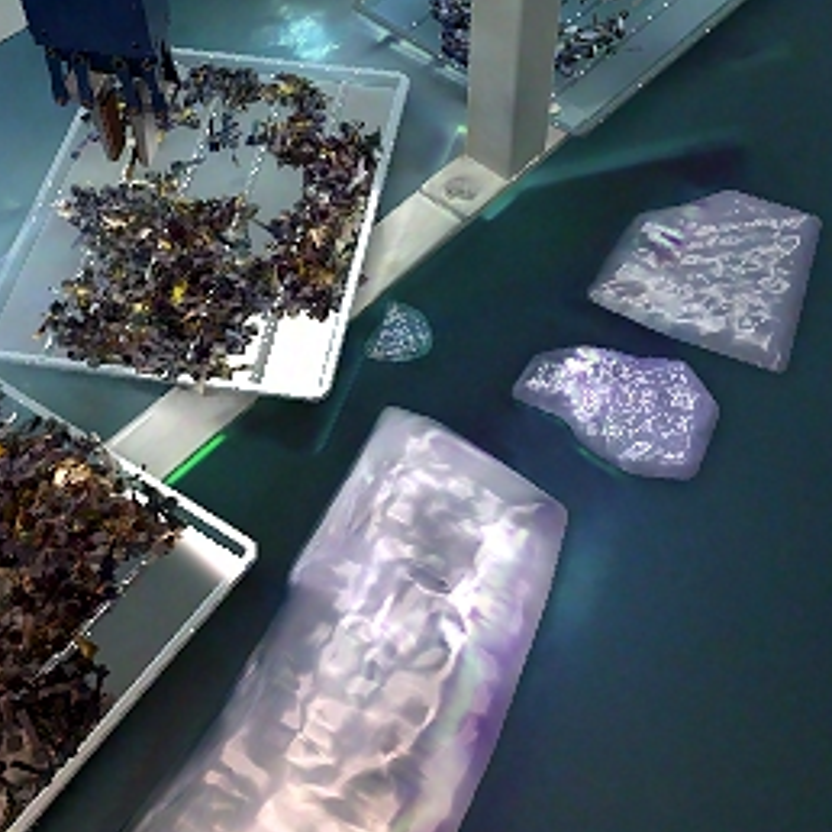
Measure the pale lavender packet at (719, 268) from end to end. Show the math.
Real size ≈ 13.2 cm
Edge pixels: (619, 235), (802, 296)
Size in the image = sqrt((802 - 619)^2 + (296 - 235)^2) = 193 px
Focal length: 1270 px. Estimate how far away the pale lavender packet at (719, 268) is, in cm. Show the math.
Distance = focal length * real size / size in the image = 1270 * 13.2 / 193 = 86.9 cm
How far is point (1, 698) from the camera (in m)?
0.657
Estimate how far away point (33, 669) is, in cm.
68.0
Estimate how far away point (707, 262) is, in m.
0.877
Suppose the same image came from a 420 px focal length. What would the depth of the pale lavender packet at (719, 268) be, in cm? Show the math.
Distance = focal length * real size / size in the image = 420 * 13.2 / 193 = 28.7 cm
